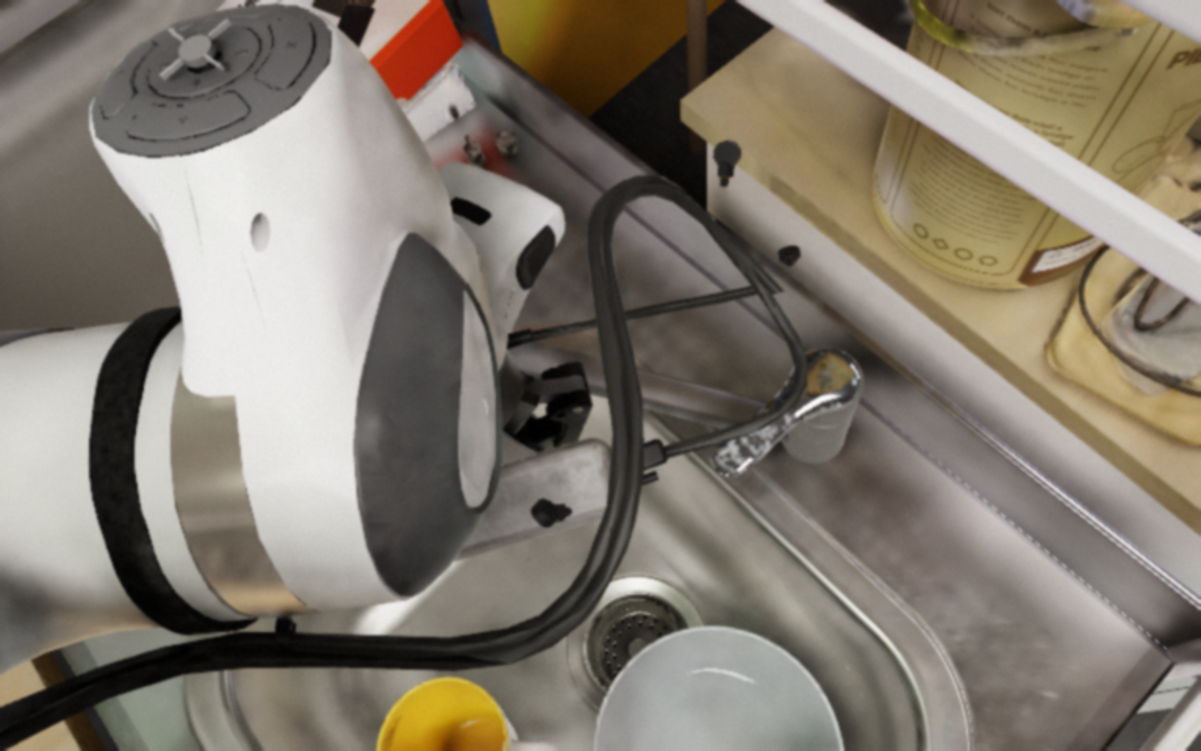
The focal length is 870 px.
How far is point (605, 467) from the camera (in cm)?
35.7
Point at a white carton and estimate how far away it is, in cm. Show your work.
Pixel: (446, 100)
Endpoints: (426, 83), (452, 121)
Apparent size = √((452 - 426)² + (121 - 83)²) = 46 px
Actual size ≈ 4.2 cm
Depth = focal length × actual size / apparent size = 870 × 4.2 / 46 = 79.4 cm
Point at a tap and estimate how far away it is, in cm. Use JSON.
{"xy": [820, 441], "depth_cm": 57.3}
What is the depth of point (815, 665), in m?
0.683
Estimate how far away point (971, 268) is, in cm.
62.8
